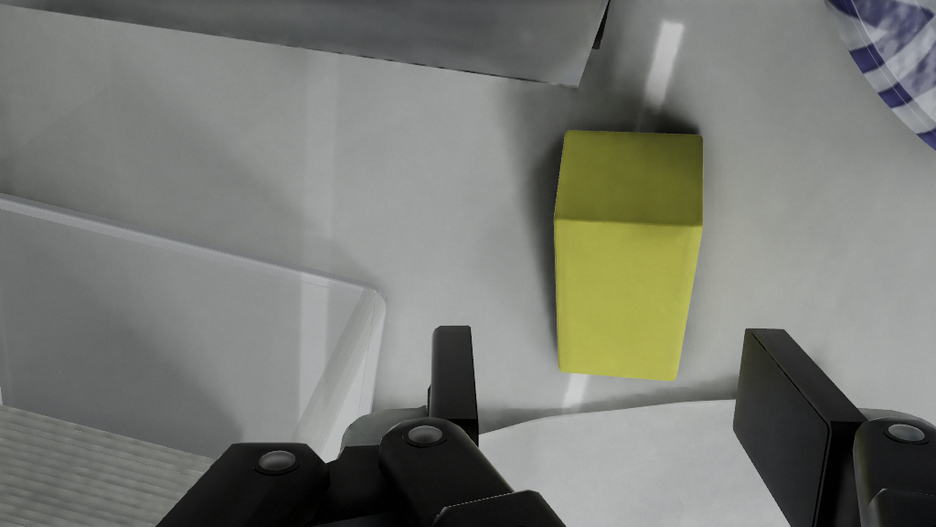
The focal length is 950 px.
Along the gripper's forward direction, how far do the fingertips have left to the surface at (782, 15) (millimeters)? 34 mm
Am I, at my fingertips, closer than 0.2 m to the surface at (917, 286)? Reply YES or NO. YES
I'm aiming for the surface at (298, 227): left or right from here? left
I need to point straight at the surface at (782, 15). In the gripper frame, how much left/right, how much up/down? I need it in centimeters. 3.9 cm right and 6.0 cm up
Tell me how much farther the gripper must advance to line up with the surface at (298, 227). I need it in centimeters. 6.8 cm
